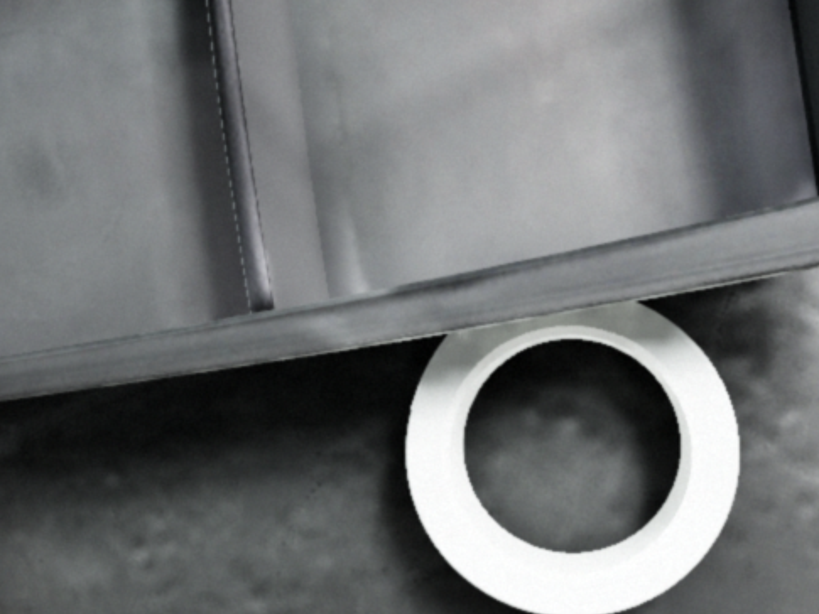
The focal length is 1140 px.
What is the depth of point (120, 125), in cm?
19.1
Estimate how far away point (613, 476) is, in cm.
18.2
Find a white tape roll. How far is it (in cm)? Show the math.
Position in the image: (716, 430)
Edge pixels: (410, 493), (737, 437)
Size in the image = √((737 − 410)² + (493 − 437)²) = 332 px
True size ≈ 4.7 cm
Depth = focal length × true size ÷ size in the image = 1140 × 4.7 ÷ 332 = 16.1 cm
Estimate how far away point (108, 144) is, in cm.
19.1
